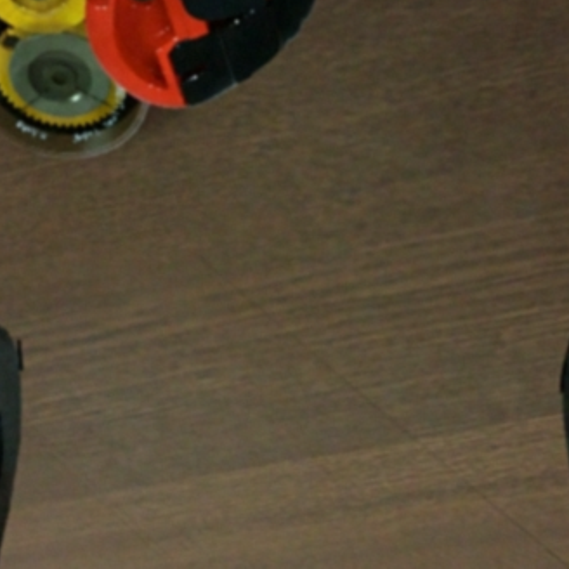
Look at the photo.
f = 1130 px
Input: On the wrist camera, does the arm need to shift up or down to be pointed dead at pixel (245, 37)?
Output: Move the hand up.
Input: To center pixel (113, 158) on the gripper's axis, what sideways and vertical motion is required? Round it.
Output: It's 2 in left and 2 in down.
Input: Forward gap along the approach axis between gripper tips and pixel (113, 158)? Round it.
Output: 7 in from the fingertips.
